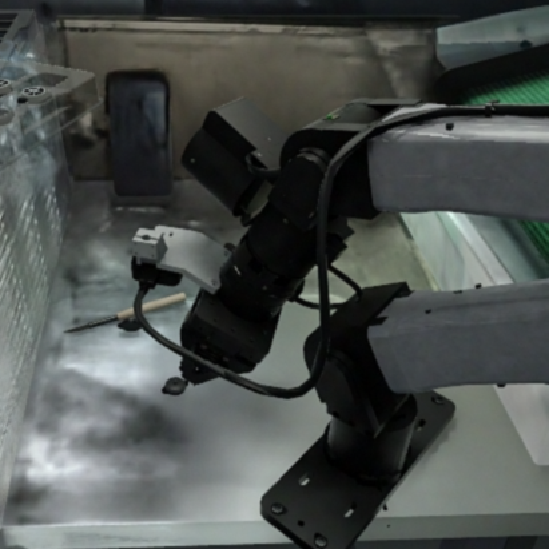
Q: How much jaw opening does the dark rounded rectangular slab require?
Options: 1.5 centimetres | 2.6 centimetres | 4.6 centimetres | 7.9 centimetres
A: 7.9 centimetres
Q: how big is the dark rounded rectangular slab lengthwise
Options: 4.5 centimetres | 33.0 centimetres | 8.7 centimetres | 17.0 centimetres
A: 17.0 centimetres
